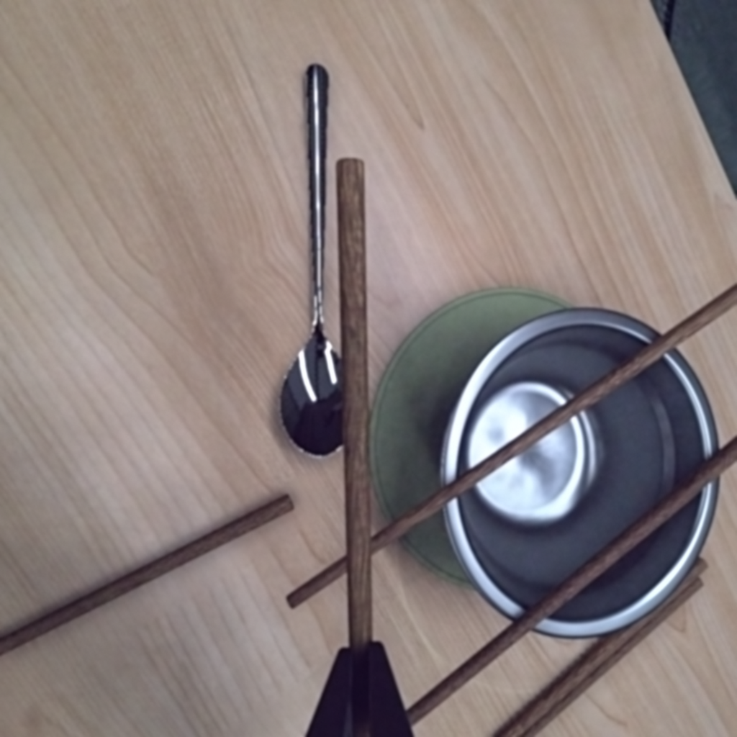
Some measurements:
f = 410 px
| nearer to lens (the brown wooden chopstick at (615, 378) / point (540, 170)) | brown wooden chopstick at (615, 378) |
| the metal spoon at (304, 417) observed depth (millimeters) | 187 |
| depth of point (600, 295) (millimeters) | 237 |
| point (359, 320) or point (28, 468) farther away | point (28, 468) |
